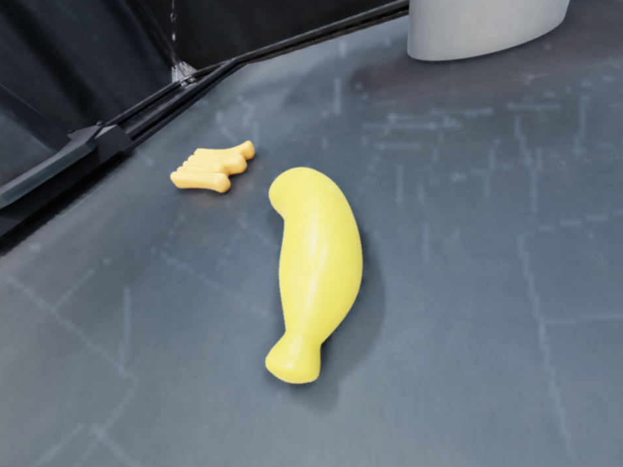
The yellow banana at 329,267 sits 7.0 cm from the camera.
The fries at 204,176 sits 17.4 cm from the camera.
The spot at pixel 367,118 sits 18.1 cm from the camera.
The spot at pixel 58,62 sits 41.3 cm from the camera.
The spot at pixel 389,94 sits 19.6 cm from the camera.
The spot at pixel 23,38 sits 37.6 cm from the camera.
